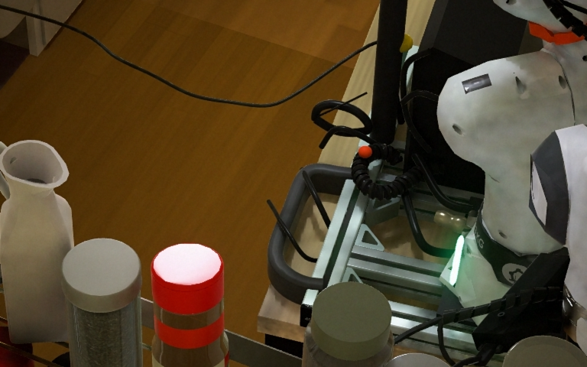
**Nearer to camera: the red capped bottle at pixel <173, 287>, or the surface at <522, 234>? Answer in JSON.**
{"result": "red capped bottle at pixel <173, 287>"}

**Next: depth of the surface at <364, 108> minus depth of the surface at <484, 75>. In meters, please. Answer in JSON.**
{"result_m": 0.6}

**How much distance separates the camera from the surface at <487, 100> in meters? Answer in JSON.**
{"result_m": 1.7}

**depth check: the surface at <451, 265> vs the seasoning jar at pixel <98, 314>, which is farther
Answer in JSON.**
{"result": "surface at <451, 265>"}

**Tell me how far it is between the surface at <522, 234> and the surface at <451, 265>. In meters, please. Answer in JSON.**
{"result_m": 0.2}

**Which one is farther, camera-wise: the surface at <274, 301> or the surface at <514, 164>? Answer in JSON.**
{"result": "surface at <274, 301>"}

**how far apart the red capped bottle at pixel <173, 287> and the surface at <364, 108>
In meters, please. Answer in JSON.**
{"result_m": 1.4}

